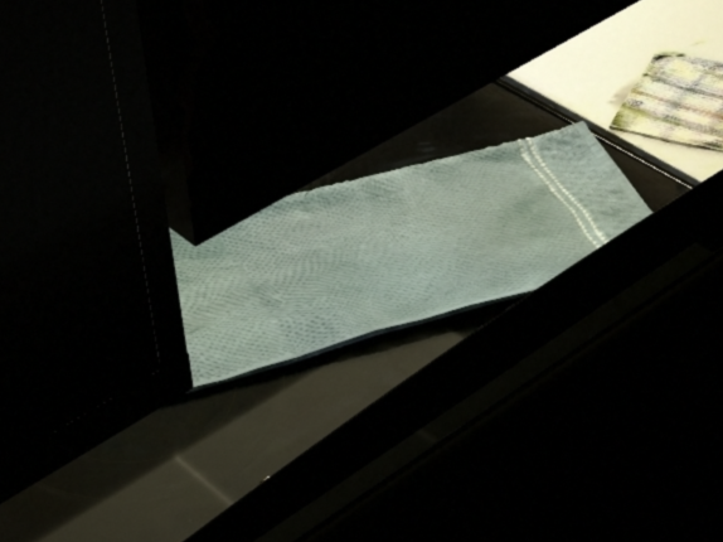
please estimate depth for the spot at (x=630, y=93)
Reply in plain English.
=> Roughly 1678mm.
Distance from camera: which is greater, the spot at (x=267, y=131) or the spot at (x=689, y=120)? Reply in plain English.
=> Probably the spot at (x=689, y=120).
The spot at (x=668, y=538) — depth? Reply in plain English.
=> Its depth is about 1157mm.
What is the depth value of the spot at (x=683, y=286)? Reply in plain English.
=> It's about 1047mm away.
Depth of the spot at (x=73, y=513) from the viewer? Reply in plain English.
=> Its depth is about 1297mm.
Range to the spot at (x=151, y=361)? Reply in plain English.
=> Approximately 676mm.
